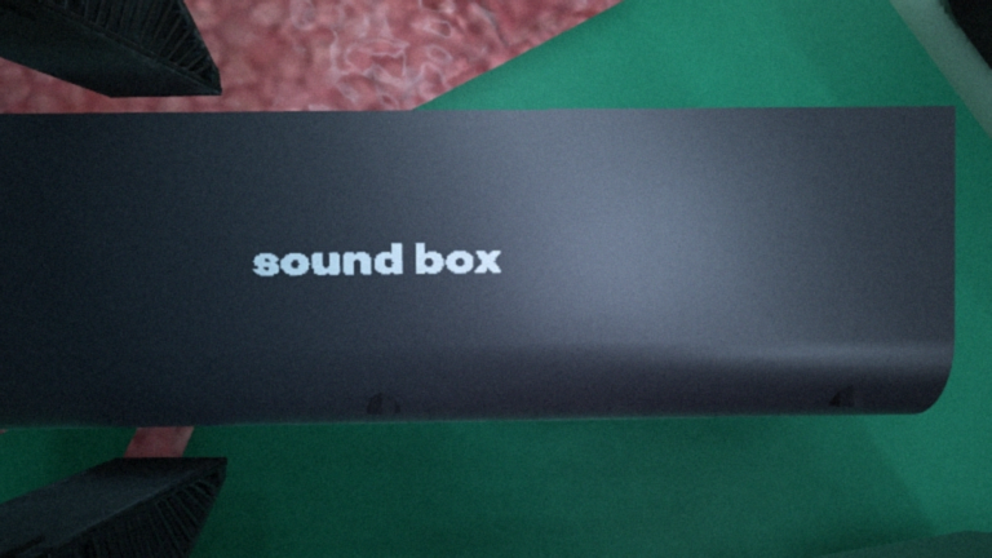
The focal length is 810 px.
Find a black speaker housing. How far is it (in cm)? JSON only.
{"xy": [668, 212], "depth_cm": 15.3}
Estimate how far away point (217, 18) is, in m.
0.253
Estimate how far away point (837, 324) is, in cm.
15.5
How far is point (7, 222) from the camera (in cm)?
15.0
